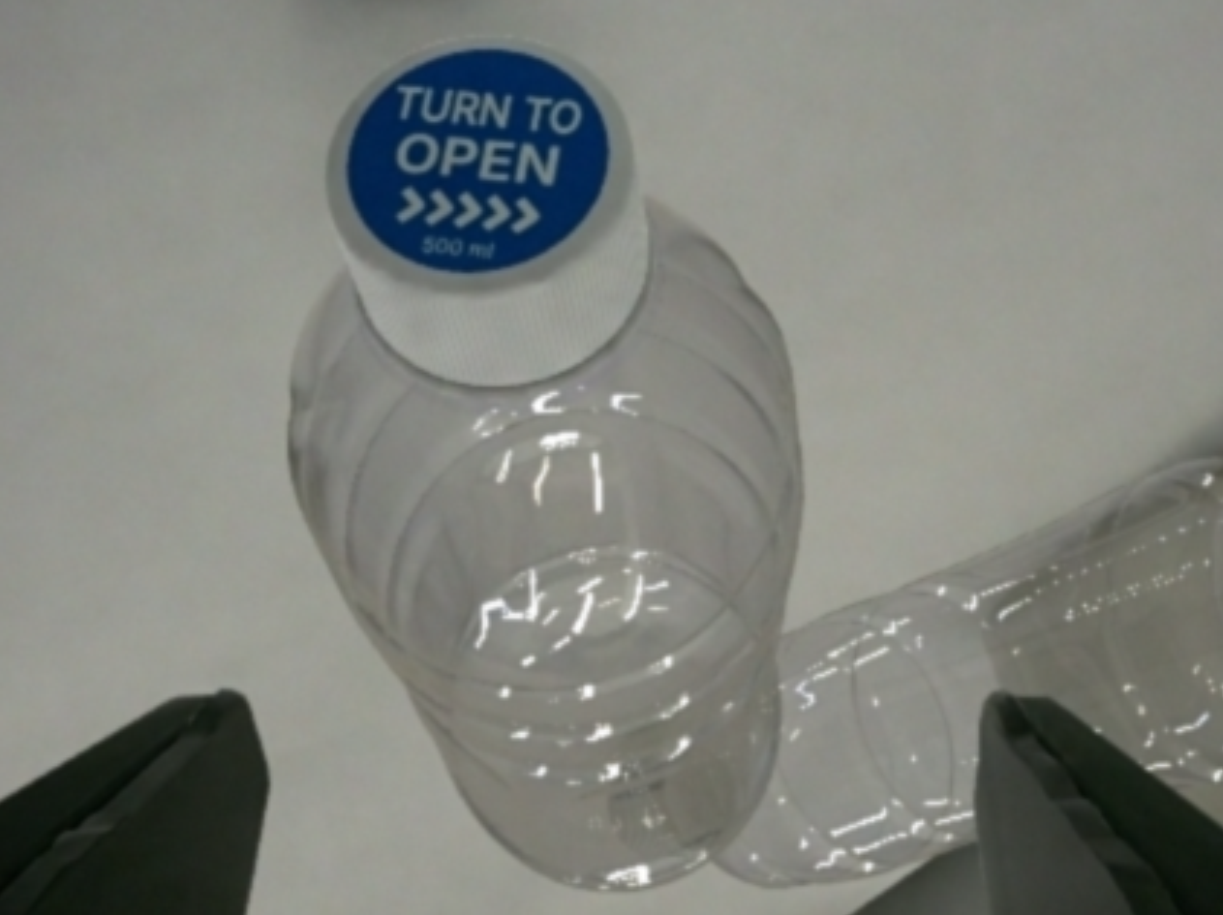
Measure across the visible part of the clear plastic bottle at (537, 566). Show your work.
Physical span ≈ 5.7 cm
Opposite edges: (349, 609), (801, 507)
Apparent span = √((801 − 349)² + (609 − 507)²) = 463 px
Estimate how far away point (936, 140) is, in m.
0.266
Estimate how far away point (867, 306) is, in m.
0.309
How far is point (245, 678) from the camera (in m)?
0.372
